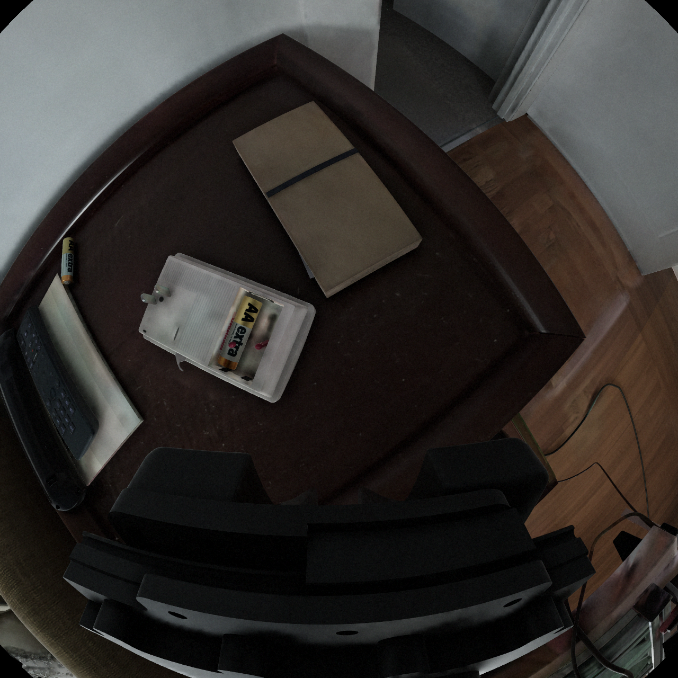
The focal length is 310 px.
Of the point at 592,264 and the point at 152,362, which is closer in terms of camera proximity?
the point at 152,362

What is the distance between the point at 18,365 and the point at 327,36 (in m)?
0.550

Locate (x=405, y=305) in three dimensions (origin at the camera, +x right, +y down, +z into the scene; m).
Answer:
(0.050, -0.025, 0.231)

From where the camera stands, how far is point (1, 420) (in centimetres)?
33.2

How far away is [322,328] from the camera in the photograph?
0.231m

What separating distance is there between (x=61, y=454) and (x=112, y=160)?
0.982 ft

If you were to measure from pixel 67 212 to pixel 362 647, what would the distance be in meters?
0.393

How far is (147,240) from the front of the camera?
24.0 cm

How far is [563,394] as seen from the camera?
87.0 centimetres

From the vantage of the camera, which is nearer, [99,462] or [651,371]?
[99,462]

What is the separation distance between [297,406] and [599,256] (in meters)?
1.285

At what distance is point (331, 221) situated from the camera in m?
0.214

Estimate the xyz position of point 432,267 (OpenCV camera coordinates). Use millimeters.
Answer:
(72, -55, 232)

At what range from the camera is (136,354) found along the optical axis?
23.4 cm

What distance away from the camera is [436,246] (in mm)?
233

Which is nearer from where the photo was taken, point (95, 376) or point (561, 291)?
point (95, 376)

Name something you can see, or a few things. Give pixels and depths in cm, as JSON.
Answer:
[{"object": "brown notebook", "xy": [342, 232], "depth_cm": 21.3}, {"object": "battery", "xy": [69, 240], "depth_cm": 23.2}, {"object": "white box", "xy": [208, 308], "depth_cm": 19.3}, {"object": "black remote", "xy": [43, 368], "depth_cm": 20.8}]

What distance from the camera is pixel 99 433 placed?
226 millimetres
